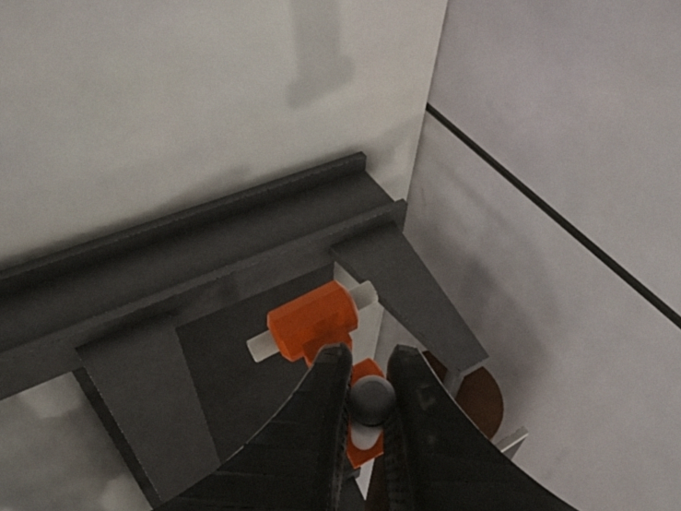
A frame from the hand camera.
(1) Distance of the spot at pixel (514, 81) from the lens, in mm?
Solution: about 265mm
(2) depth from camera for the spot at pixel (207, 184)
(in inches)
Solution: about 10.9in
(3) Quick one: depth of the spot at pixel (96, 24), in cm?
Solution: about 20.5cm
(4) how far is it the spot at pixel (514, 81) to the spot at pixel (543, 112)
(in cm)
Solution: about 2.1cm
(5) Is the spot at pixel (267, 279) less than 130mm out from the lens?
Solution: no
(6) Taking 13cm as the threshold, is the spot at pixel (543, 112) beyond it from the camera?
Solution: yes
